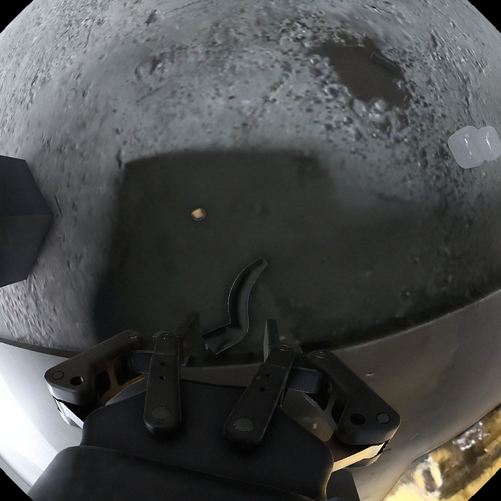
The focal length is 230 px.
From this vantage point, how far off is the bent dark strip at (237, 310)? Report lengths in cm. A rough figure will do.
21

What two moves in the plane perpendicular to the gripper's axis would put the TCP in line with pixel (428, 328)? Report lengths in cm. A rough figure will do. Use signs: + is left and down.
-21, 4

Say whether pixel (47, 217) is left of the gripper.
yep

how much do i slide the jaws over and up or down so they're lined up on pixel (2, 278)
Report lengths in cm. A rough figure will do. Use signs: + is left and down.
32, -2

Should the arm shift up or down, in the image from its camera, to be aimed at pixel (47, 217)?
up

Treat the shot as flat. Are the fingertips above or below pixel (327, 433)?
above

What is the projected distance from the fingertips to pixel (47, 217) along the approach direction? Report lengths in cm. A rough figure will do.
5

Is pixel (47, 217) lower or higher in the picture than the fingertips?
higher

